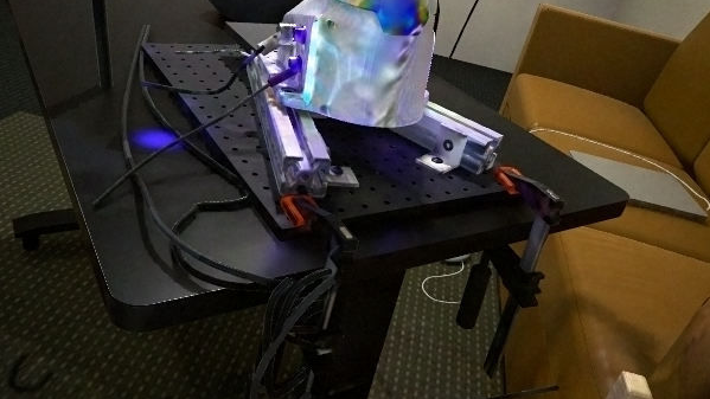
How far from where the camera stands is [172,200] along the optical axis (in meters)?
0.49

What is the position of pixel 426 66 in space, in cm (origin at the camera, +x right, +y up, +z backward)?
(7.4, 13.9, -58.6)

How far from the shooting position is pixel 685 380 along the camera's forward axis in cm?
60.9

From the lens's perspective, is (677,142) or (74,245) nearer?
(74,245)

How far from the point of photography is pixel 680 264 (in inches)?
44.98

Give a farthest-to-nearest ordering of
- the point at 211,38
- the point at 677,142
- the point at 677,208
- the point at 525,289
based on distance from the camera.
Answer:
the point at 677,142 → the point at 677,208 → the point at 211,38 → the point at 525,289

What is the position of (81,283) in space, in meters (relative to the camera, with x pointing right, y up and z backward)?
(-0.684, -0.210, -1.413)

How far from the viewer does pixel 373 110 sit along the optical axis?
1.813ft

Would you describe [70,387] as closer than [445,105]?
No

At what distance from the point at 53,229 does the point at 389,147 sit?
3.844 feet

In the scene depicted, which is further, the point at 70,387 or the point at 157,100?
the point at 70,387

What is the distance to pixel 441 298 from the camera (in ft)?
5.36

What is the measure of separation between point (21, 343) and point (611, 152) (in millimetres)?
1579

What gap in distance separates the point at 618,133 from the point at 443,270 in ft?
2.36

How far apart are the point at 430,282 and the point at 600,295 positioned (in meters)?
0.73

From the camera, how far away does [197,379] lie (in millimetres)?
1235

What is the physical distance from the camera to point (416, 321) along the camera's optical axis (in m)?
1.53

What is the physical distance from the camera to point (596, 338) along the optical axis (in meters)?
0.90

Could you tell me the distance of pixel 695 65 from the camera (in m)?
1.88

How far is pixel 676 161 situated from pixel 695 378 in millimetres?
1369

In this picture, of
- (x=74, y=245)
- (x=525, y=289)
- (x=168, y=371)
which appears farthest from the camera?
(x=74, y=245)

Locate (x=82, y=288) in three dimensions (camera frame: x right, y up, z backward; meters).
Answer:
(-0.675, -0.220, -1.400)

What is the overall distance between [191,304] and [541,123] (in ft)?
5.13
